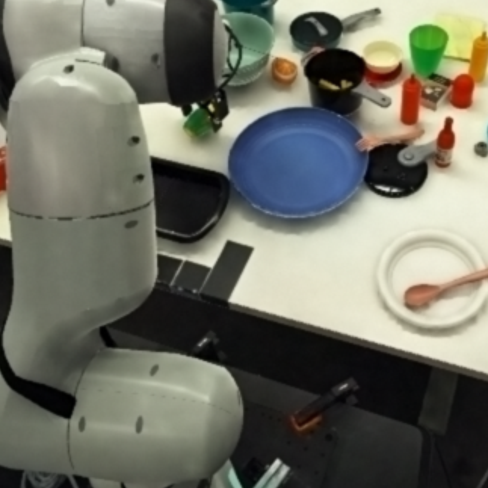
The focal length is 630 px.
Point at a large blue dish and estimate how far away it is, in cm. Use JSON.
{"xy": [287, 182], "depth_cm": 113.2}
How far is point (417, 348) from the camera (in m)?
0.948
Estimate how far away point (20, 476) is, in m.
0.901
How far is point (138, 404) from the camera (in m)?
0.511
